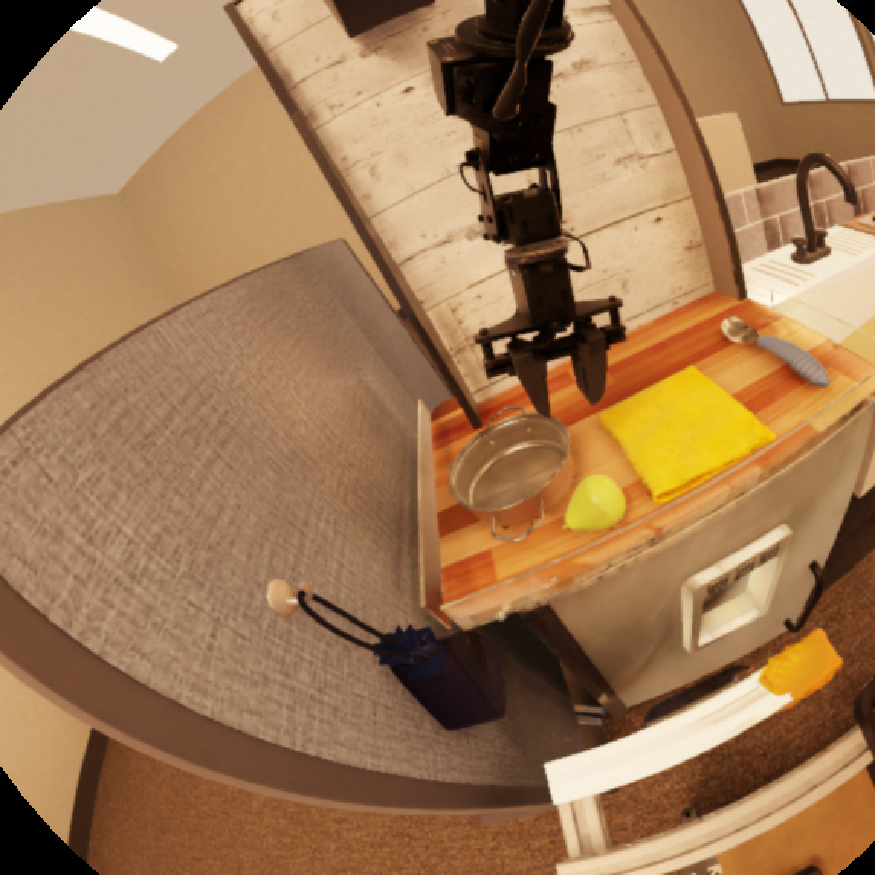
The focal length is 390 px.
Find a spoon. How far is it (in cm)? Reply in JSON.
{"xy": [735, 327], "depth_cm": 31.3}
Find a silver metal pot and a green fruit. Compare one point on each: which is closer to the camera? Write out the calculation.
Silver metal pot: at (518, 474), depth: about 31.7 cm
Green fruit: at (588, 515), depth: about 22.3 cm
Compare the depths: 22.3 < 31.7
Closer to the camera: green fruit
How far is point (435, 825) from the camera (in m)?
0.472
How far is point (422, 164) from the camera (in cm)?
29.2
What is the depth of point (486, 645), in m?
0.252
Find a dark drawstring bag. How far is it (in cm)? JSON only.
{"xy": [472, 675], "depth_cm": 20.6}
